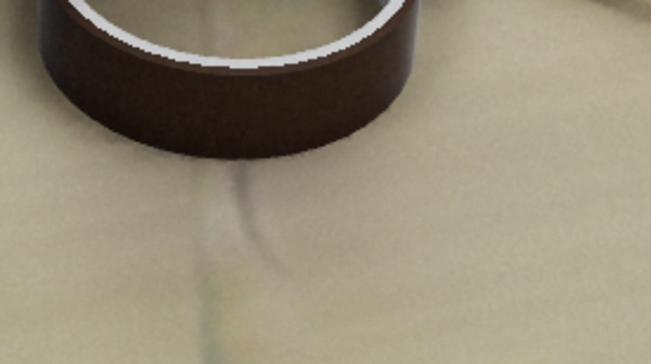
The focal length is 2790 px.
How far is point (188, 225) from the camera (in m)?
0.330
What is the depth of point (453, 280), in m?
0.325
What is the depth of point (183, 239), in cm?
32.8
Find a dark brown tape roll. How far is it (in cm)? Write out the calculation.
Position in the image: (173, 102)
Endpoints: (38, 0), (421, 0)
Apparent span = 421 - 38 = 383 px
Actual span ~ 4.7 cm
Distance from the camera = focal length * actual span / apparent span = 2790 * 4.7 / 383 = 34.2 cm
